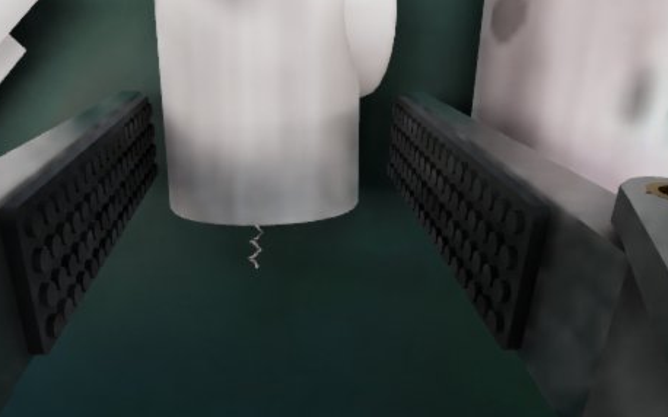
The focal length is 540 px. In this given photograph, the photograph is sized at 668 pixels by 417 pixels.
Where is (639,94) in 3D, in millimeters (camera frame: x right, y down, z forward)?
(59, -22, 111)

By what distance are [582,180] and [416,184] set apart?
4.1 cm

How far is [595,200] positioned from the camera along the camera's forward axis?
2.53 inches

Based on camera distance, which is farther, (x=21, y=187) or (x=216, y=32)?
(x=216, y=32)

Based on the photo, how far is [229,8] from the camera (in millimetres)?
99

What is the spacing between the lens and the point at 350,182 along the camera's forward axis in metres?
0.120

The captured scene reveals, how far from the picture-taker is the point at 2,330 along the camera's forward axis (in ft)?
0.186

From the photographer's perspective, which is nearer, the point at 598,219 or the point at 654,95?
the point at 598,219

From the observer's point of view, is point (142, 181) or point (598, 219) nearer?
point (598, 219)

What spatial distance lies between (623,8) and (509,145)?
0.145 ft

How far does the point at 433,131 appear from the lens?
101 millimetres

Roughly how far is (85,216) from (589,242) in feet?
0.215

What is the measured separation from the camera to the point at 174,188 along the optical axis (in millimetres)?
116

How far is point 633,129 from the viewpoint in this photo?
0.112 metres

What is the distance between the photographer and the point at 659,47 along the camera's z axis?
11.0 cm

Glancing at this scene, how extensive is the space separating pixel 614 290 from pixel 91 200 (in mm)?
69

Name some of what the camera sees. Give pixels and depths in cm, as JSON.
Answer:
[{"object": "tube", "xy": [283, 78], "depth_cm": 10.3}]

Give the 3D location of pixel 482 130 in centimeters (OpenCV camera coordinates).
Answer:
(2.5, -1.3, 9.5)
